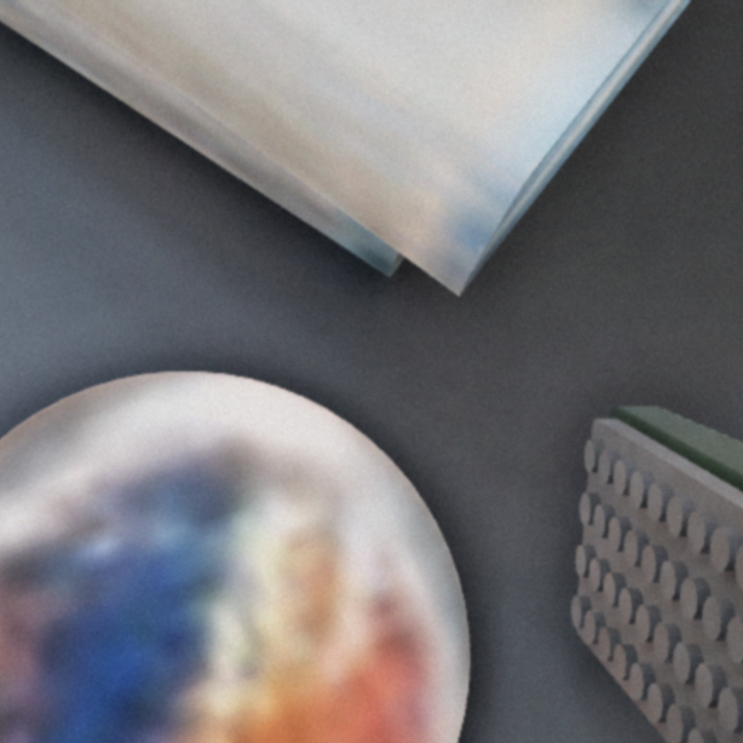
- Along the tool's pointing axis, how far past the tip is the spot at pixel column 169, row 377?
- 0.9 cm
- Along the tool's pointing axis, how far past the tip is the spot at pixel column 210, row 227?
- 2.8 cm
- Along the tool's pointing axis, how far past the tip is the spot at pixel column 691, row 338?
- 2.2 cm
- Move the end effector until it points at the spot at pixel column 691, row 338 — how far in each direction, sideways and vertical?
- right: 6.0 cm / up: 1.4 cm
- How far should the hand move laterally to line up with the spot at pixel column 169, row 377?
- left: 0.2 cm
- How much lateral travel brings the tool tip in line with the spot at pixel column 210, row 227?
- right: 0.3 cm
